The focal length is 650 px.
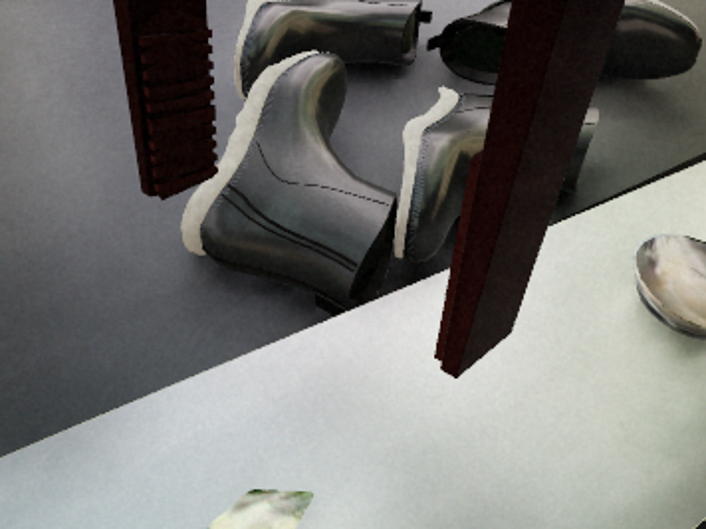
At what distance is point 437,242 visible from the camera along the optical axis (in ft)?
1.500

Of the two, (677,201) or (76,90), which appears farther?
(76,90)

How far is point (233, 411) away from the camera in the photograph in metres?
0.363

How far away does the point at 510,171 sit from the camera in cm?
10.0

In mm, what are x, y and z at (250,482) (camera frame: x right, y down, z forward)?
(-53, 113, 333)

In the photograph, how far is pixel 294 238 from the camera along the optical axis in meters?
0.444

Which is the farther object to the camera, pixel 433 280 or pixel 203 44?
pixel 433 280

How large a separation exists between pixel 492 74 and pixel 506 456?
19.44 inches

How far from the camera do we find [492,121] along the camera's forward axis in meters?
0.099

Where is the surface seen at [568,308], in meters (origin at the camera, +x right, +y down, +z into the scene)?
(0.147, 0.030, 0.436)

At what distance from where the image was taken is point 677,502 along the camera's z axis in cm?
33.8

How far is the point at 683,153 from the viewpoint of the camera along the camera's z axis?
25.47 inches

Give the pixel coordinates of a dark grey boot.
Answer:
(274,203)

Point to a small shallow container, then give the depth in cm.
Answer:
[687, 282], 43.9 cm

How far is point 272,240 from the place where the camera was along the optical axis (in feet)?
1.466

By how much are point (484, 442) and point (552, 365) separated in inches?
2.98

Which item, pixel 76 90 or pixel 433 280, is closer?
pixel 433 280

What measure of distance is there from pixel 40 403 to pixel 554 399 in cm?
31.2

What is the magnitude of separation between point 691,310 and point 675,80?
44.3cm
